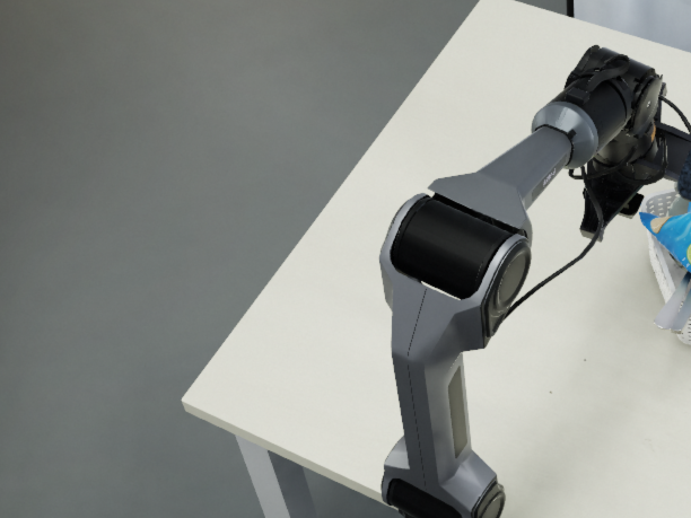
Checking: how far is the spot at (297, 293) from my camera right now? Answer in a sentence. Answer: From the viewpoint of this photo, the spot at (297, 293) is 1.7 m away.
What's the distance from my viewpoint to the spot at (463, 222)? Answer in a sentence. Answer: The z-distance from the camera to the spot at (463, 222) is 1.1 m.
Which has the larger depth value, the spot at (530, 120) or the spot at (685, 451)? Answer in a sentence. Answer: As for the spot at (530, 120) and the spot at (685, 451), the farther away is the spot at (530, 120).
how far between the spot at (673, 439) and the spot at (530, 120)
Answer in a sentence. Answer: The spot at (673, 439) and the spot at (530, 120) are 0.5 m apart.
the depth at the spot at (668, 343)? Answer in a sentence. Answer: The camera is separated from the spot at (668, 343) by 1.6 m.
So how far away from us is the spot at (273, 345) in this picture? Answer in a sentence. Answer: Along the camera's viewing axis, the spot at (273, 345) is 1.6 m out.
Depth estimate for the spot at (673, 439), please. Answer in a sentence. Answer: The photo places the spot at (673, 439) at a depth of 1.5 m.
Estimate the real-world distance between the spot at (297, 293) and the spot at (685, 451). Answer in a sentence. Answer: distance from the spot at (297, 293) to the spot at (685, 451) is roughly 0.5 m
